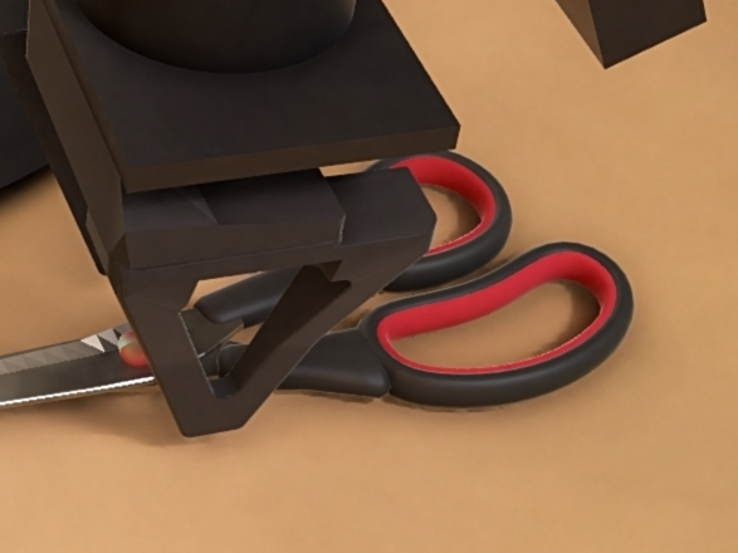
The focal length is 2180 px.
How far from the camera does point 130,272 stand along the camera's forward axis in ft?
1.336

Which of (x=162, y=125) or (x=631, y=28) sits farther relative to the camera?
(x=631, y=28)

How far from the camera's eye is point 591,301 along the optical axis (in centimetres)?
54.4

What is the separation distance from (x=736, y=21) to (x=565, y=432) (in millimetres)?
185

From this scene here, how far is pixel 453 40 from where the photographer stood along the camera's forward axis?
2.020 ft

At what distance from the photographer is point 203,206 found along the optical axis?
0.410m

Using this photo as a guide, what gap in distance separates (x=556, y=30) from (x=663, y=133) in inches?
1.97

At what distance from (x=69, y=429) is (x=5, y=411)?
0.59 inches

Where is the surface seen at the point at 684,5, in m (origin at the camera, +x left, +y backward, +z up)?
(-0.066, -0.455, 0.056)

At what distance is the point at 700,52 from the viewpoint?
2.066 feet

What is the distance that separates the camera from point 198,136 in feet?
1.297

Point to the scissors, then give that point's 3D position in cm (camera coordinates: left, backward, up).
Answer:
(332,361), at (0.8, -50.1, -1.9)

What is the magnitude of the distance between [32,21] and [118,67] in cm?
4.1

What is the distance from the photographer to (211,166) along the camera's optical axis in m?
0.393

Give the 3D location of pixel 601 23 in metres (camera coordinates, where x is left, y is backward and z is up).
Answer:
(-0.048, -0.449, 0.052)

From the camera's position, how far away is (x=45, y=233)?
0.532 meters

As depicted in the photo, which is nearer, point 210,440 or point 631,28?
point 631,28

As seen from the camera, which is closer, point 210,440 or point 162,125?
point 162,125
